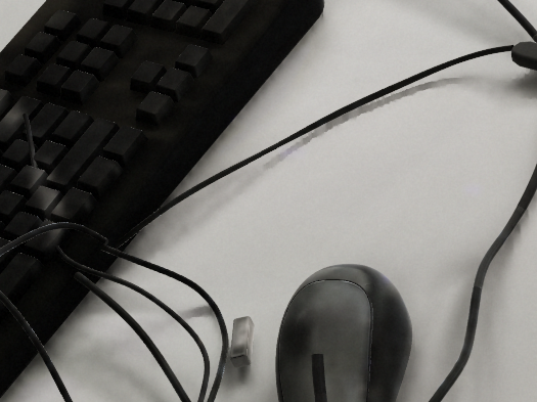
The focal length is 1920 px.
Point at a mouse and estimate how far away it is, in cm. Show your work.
Location: (322, 340)
Edge pixels: (276, 345), (409, 359)
Span in the image = √((409 - 276)² + (359 - 345)²) = 134 px
Real span ≈ 6.3 cm
Distance = focal length · real span / span in the image = 1920 · 6.3 / 134 = 90.3 cm
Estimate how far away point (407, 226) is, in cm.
97.8
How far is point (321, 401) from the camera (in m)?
0.874
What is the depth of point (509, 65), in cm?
103.8
